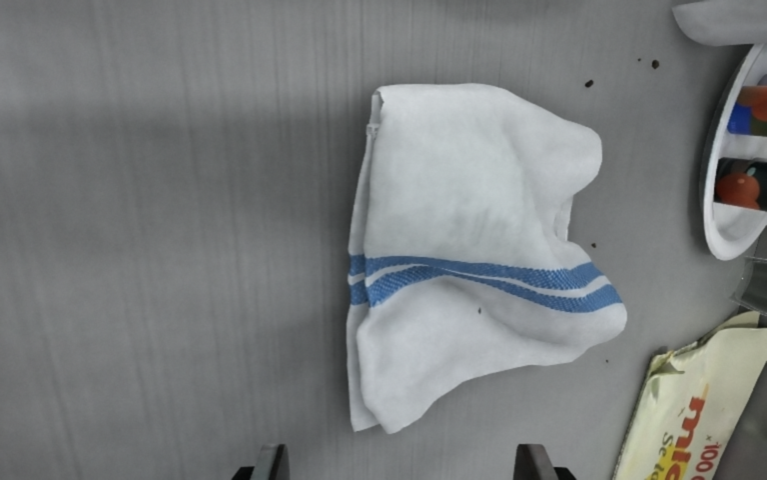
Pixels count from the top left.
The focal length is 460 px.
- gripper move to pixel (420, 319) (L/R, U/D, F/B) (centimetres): 1.1 right, then 0.5 up, then 7.3 forward
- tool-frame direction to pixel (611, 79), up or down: up
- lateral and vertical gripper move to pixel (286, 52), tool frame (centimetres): 4.1 left, then 11.7 up
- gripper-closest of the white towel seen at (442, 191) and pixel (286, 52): white towel seen at (442, 191)
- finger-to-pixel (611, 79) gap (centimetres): 26.0
